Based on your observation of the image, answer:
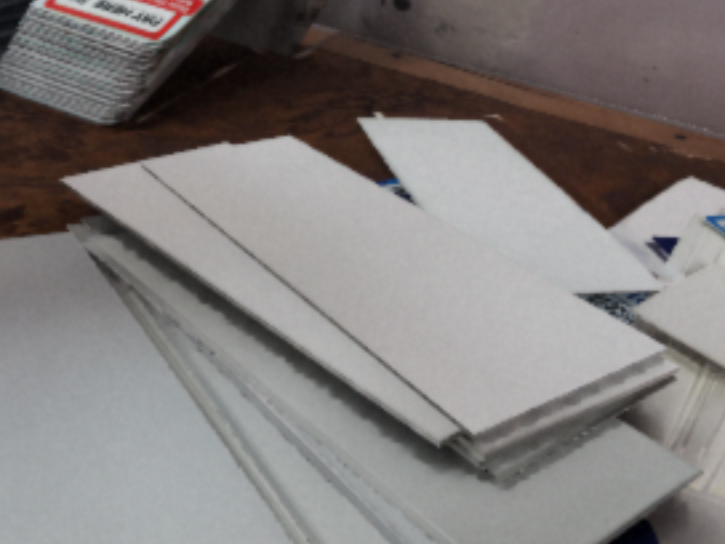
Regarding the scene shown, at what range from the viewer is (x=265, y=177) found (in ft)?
1.52

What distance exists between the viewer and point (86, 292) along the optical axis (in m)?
0.39

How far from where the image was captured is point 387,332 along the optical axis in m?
0.34

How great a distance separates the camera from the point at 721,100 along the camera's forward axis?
65.9 centimetres

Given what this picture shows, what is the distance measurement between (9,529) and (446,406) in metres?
0.12

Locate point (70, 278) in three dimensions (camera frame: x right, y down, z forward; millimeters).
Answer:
(-117, 1, 401)

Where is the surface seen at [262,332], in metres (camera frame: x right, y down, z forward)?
(-0.036, 0.021, 0.358)

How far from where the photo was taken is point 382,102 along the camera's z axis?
2.152 ft

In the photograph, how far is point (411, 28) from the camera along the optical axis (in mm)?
754

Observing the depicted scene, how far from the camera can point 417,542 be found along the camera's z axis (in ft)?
0.87

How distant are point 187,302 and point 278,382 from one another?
0.216 feet

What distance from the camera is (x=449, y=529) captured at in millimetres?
268

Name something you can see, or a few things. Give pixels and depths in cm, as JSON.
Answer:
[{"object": "white card", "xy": [473, 313], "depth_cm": 34.9}]
